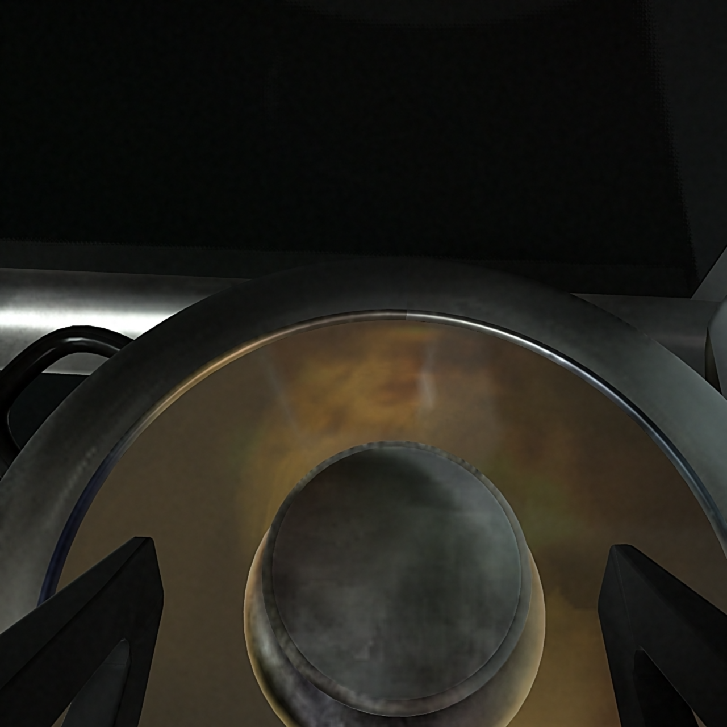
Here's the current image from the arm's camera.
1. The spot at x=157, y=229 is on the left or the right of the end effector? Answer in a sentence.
I'm going with left.
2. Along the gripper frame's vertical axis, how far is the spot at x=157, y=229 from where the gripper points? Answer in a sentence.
For the arm to point straight at the spot at x=157, y=229, its up/down shift in gripper coordinates is 35 mm down.
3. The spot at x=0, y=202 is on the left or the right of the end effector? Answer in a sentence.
I'm going with left.
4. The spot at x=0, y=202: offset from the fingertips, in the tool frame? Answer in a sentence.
Using the gripper's own axes, the move from the fingertips to the spot at x=0, y=202 is 203 mm left, 19 mm down and 279 mm forward.
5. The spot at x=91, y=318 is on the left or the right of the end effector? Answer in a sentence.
I'm going with left.
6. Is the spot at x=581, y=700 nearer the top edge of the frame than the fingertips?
No.
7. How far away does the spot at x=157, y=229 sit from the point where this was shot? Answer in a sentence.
The camera is 375 mm from the spot at x=157, y=229.
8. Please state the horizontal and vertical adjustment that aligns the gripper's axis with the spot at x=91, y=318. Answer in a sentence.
The sideways and vertical offset from the gripper's axis to the spot at x=91, y=318 is 183 mm left and 103 mm down.
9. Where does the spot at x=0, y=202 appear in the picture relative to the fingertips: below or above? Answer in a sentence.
The spot at x=0, y=202 appears above the fingertips in the picture.
